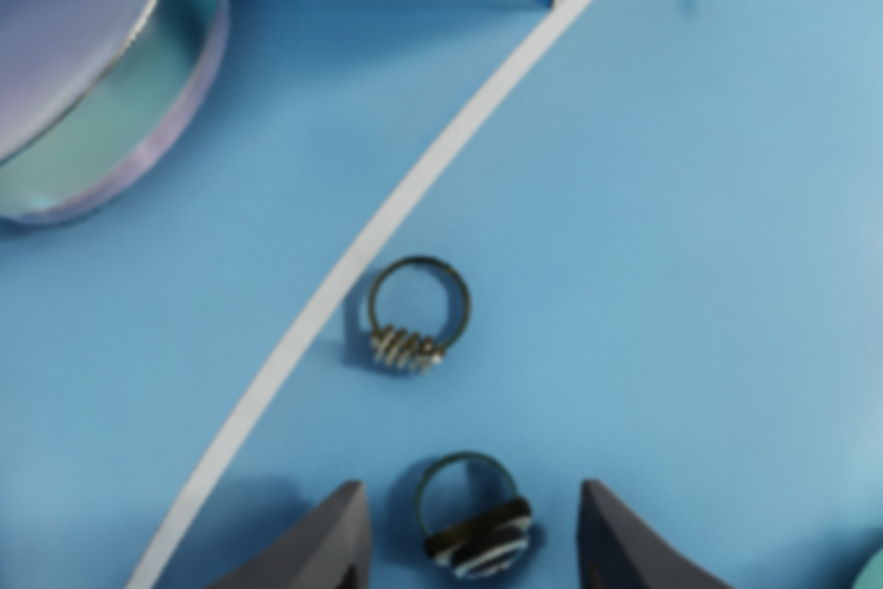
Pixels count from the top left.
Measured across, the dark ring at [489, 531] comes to 20 mm.
